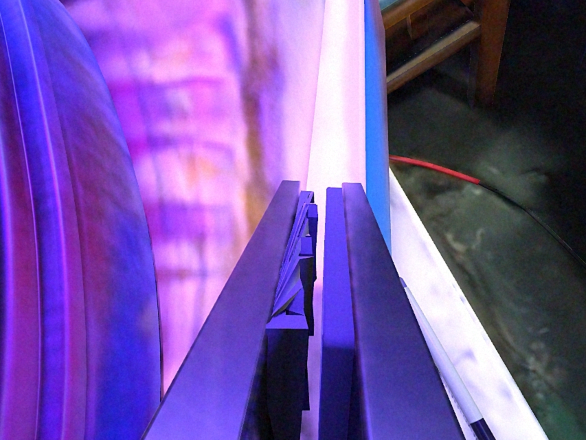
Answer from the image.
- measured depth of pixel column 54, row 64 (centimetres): 8.2
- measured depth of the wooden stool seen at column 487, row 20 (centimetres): 70.5
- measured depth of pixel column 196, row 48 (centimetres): 9.2
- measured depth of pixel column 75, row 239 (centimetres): 6.6
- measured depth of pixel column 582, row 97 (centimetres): 88.8
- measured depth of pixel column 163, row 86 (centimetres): 9.3
